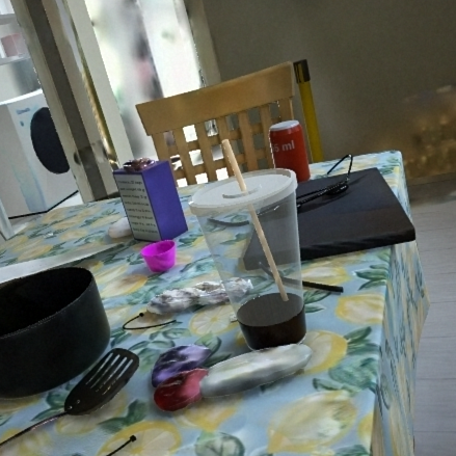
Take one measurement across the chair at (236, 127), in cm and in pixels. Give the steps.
Actual size ~ 37.3 cm
Endpoints: (156, 150), (292, 111)
Size in pixels = sqrt((292 - 156)**2 + (150 - 111)**2) = 141 px
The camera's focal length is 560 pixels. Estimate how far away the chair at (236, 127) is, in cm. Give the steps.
Distance = focal length * actual size / size in pixels = 560 * 37.3 / 141 = 148.1 cm
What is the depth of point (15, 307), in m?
0.780
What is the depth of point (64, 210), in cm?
149.3
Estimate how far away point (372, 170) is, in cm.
102.0
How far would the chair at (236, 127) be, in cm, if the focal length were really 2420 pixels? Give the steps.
Distance = focal length * actual size / size in pixels = 2420 * 37.3 / 141 = 640.2 cm
